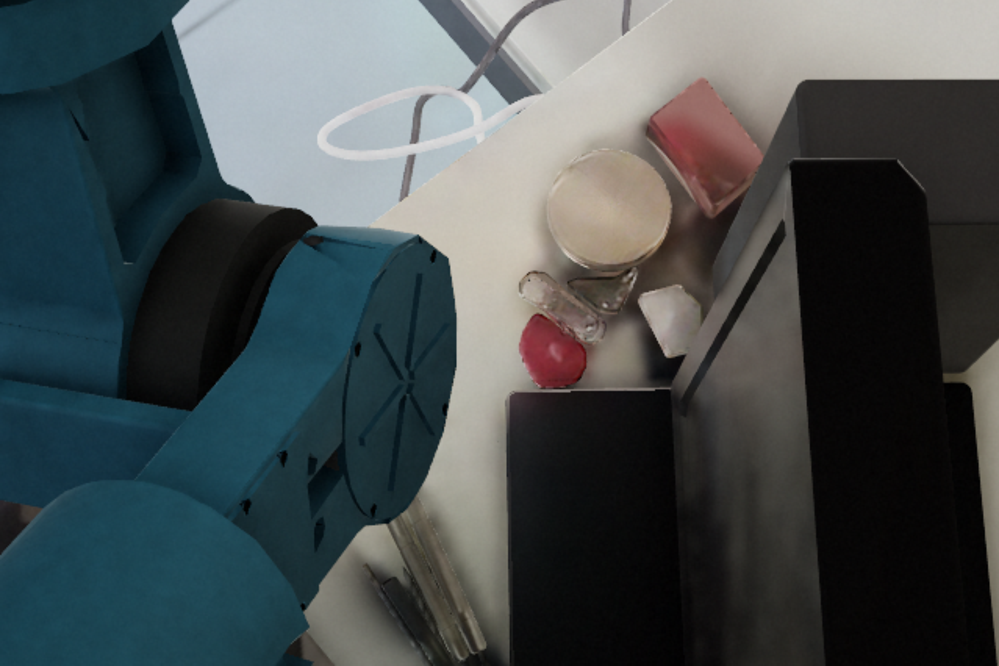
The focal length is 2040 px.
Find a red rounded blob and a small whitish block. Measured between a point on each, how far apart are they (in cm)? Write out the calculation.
Red rounded blob: at (558, 349), depth: about 74.2 cm
Small whitish block: at (676, 335), depth: about 74.2 cm
Difference across the image: about 4.3 cm
Depth difference = 74.2 - 74.2 = 0.0 cm
Total distance = sqrt(difference across the image^2 + depth difference^2) = sqrt(4.3^2 + 0.0^2) = 4.3 cm
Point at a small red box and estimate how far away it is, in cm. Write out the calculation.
Pixel: (687, 139)
Opposite edges: (670, 101), (740, 193)
Span in the image = sqrt((740 - 670)^2 + (193 - 101)^2) = 116 px
Real span: about 4.3 cm
Distance from the camera = focal length * real span / span in the image = 2040 * 4.3 / 116 = 75.6 cm
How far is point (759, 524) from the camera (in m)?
0.567
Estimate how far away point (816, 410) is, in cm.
48.7
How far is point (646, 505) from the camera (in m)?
0.720
